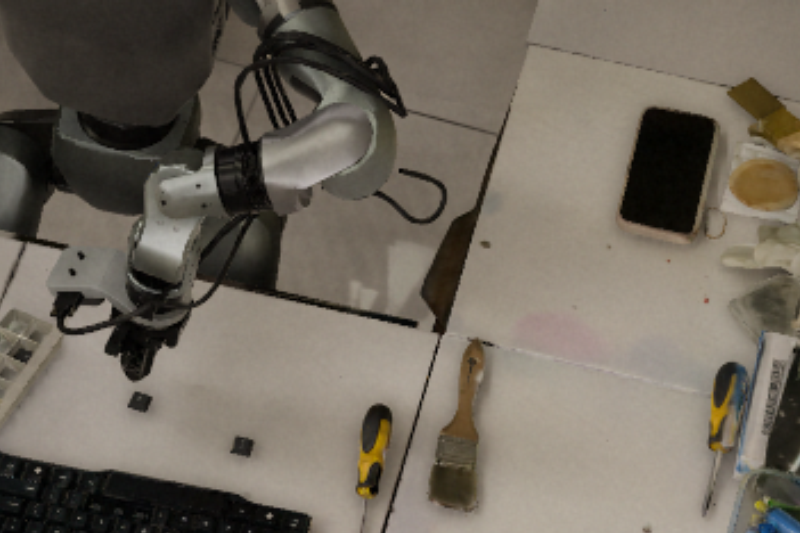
**Question:** Does the black phone at (655, 201) have a width larger than 19 cm? Yes or no?
**Answer:** no

**Question:** How far is the black keyboard at (78, 520) away from the white box at (762, 417)? Roughly is fine. Reply in plain English.
**Answer:** 61 cm or so.

**Question:** Let me know the depth of the white box at (762, 417). Roughly is fine. Reply in plain English.
**Answer:** Somewhere near 230 cm.

